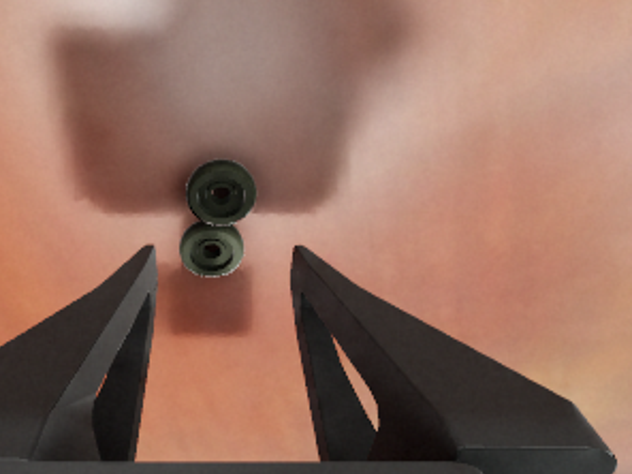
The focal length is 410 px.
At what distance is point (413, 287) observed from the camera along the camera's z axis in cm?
22.0

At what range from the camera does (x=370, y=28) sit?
0.459 feet

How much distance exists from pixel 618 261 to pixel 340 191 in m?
0.14

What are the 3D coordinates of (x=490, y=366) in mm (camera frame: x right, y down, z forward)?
(22, 17, 71)

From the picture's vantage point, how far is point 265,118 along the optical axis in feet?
0.49

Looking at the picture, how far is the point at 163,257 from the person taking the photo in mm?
177

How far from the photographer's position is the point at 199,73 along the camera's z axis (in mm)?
133

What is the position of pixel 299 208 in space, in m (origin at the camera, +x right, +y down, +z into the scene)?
(-0.011, -0.014, 0.178)

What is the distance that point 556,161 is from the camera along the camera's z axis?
7.55 inches

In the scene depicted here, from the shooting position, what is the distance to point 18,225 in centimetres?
15.0

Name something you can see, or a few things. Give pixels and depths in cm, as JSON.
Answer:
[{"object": "dark wheel", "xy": [203, 210], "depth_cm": 15.9}]

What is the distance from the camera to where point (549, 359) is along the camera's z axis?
0.28 m

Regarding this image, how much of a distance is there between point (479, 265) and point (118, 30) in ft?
0.61
